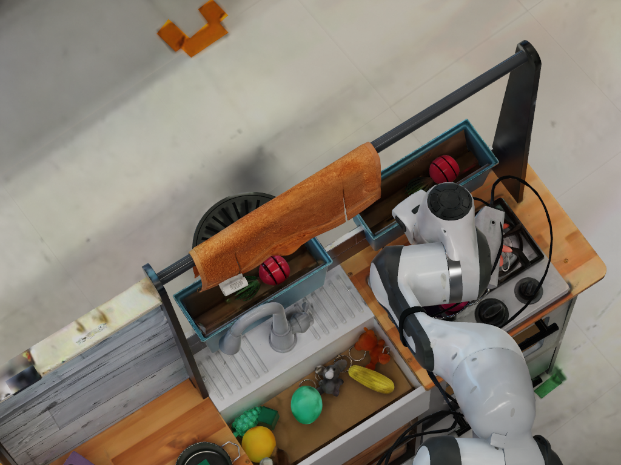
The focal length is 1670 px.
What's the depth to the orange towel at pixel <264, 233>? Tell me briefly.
Its depth is about 2.54 meters.

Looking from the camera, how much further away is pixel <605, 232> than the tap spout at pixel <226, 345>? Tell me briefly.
0.83 meters, approximately.

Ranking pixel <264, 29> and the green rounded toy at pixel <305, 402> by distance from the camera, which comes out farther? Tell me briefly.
Probably pixel <264, 29>.

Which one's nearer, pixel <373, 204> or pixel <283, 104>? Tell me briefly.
The closer one is pixel <373, 204>.

